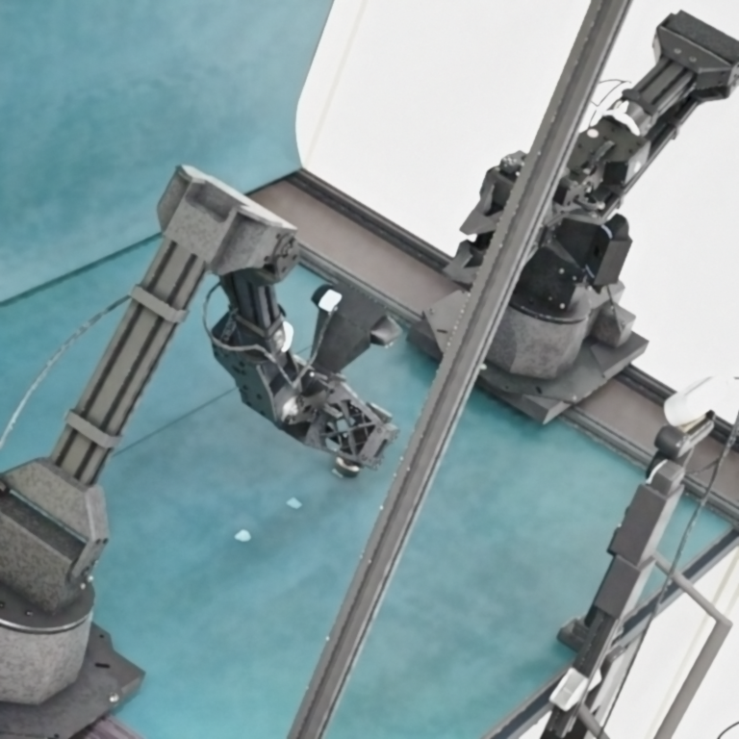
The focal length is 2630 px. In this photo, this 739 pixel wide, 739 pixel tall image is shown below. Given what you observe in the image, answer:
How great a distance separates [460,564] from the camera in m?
2.589

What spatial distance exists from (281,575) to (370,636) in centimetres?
10.6

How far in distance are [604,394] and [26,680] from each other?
105.0 cm

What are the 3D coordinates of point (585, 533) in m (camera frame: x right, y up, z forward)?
(0.223, -0.169, 2.716)

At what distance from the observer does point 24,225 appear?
8.898 feet

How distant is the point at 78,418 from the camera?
2090 millimetres

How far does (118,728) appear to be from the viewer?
2.183 m

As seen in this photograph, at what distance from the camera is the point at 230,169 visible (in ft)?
9.984

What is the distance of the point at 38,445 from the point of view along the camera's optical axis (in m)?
2.519

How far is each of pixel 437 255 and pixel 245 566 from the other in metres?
0.737

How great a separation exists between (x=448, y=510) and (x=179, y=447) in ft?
0.933

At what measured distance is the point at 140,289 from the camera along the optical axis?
2071mm

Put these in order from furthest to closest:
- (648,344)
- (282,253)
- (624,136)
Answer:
(648,344) > (624,136) > (282,253)

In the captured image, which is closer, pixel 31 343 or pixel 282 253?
pixel 282 253

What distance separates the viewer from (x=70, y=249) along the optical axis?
2784mm

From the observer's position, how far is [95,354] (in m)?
2.695

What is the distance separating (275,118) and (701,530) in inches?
28.73

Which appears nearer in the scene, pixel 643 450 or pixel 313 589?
pixel 313 589

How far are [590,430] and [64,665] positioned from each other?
908 millimetres

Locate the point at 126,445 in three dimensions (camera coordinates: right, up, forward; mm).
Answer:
(-238, -74, 2572)

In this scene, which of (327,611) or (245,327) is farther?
(327,611)

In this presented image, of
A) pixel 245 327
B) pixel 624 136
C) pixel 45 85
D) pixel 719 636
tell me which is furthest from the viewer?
pixel 624 136

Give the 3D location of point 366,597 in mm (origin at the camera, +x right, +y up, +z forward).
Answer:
(-2, -155, 1788)
